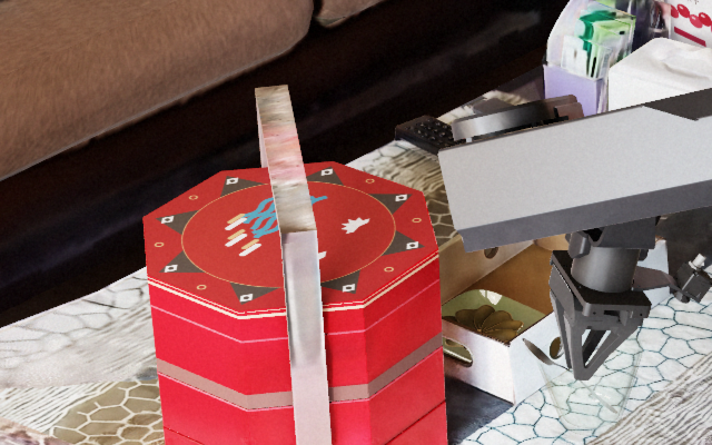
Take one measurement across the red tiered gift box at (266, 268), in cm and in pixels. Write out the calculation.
Physical size ≈ 25.7 cm
Edge pixels: (146, 274), (439, 261)
Apparent size = √((439 - 146)² + (274 - 261)²) = 293 px
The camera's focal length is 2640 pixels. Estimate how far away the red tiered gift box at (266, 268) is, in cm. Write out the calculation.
Depth = focal length × physical size / apparent size = 2640 × 25.7 / 293 = 231.6 cm
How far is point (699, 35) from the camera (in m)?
2.98
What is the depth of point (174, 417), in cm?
237.5
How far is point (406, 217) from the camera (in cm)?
237.8
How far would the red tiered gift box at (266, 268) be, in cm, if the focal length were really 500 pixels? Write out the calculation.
Depth = focal length × physical size / apparent size = 500 × 25.7 / 293 = 43.9 cm
